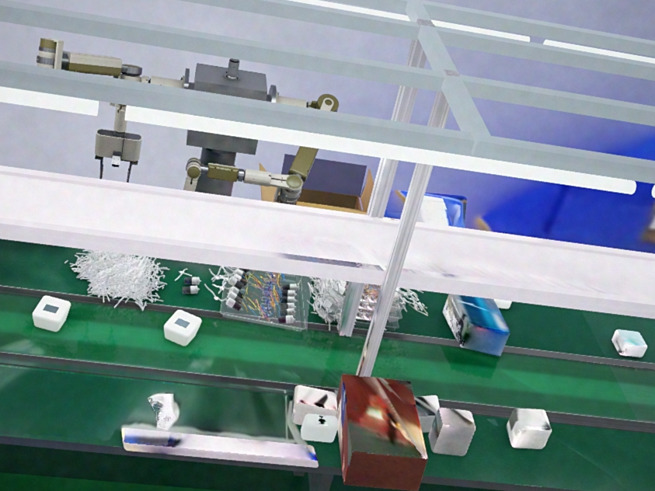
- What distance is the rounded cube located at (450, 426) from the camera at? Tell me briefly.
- Close to 286 centimeters.
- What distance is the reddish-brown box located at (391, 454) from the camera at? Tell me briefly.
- Close to 269 centimeters.
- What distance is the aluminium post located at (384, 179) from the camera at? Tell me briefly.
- Close to 299 centimeters.
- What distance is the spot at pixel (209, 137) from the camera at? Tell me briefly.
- Close to 357 centimeters.
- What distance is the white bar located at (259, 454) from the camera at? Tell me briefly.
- Close to 272 centimeters.
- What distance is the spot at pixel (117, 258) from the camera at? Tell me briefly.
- Close to 334 centimeters.
